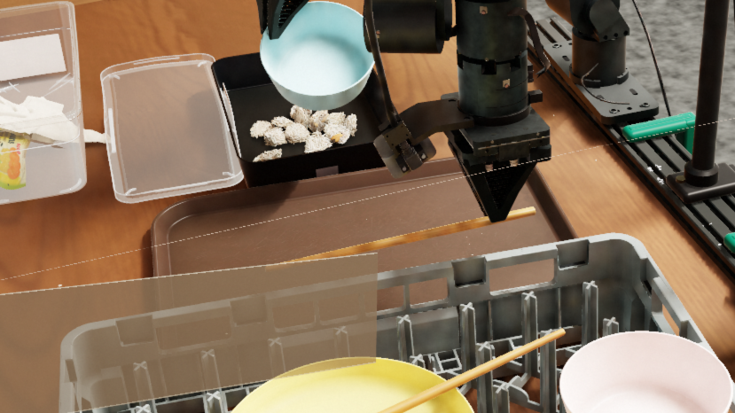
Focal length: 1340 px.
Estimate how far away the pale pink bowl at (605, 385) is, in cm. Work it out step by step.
Physical span ≈ 11.5 cm
Edge pixels: (563, 405), (730, 405)
Span in the image = 730 − 563 = 167 px
Depth = focal length × physical span / span in the image = 1340 × 11.5 / 167 = 92.3 cm
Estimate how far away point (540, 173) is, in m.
1.420
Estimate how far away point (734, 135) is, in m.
3.019
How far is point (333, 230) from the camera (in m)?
1.370
